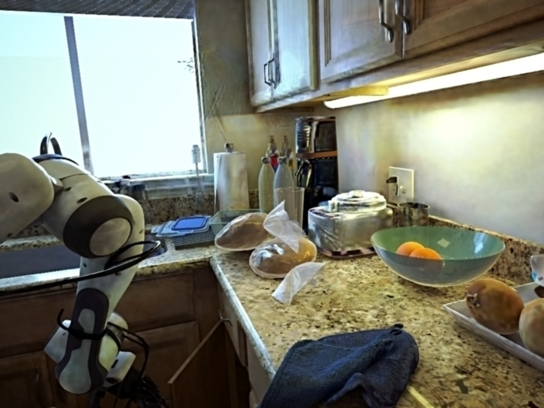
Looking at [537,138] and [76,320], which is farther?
[537,138]

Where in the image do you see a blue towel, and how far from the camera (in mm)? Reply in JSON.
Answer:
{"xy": [298, 381], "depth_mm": 510}

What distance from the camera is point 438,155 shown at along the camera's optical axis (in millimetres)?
1098

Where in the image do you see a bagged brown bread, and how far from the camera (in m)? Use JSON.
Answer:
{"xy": [279, 254], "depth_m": 0.984}

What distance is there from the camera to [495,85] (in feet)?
2.948

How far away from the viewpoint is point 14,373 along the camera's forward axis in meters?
1.059

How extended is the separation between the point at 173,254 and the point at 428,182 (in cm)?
84.0

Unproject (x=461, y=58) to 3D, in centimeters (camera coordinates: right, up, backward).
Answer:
(30.8, 23.7, -60.7)

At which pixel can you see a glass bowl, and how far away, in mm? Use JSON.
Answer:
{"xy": [469, 256], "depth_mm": 942}

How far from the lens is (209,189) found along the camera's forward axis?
178.2 cm

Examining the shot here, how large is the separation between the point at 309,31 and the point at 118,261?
827 mm

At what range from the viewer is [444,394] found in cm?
52.3

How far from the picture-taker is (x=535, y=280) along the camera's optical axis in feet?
2.470

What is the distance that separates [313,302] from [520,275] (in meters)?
0.488

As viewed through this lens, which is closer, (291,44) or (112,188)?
(291,44)

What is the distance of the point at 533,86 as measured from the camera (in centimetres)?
81.3

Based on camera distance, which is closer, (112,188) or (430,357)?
(430,357)

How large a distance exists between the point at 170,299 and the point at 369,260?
620 mm

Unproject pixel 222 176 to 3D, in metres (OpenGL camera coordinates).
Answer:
(-0.213, 0.121, -1.619)

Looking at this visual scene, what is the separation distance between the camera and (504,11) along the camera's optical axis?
0.506 metres
